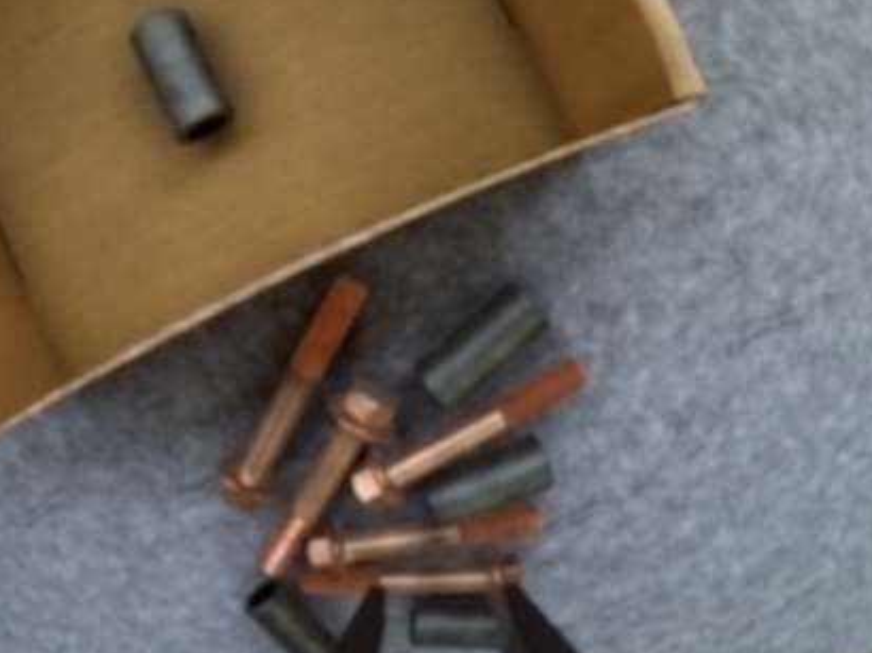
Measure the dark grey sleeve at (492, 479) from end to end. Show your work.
Actual span ≈ 3.5 cm
Edges: (430, 504), (546, 459)
Span in pixels = √((546 - 430)² + (504 - 459)²) = 124 px
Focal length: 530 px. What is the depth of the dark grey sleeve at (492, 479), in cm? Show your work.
Distance = focal length × actual span / span in pixels = 530 × 3.5 / 124 = 15.0 cm
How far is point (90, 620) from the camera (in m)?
0.19
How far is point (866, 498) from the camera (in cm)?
17.1
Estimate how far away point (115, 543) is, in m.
0.18
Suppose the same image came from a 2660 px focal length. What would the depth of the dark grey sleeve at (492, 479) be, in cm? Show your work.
Distance = focal length × actual span / span in pixels = 2660 × 3.5 / 124 = 75.1 cm
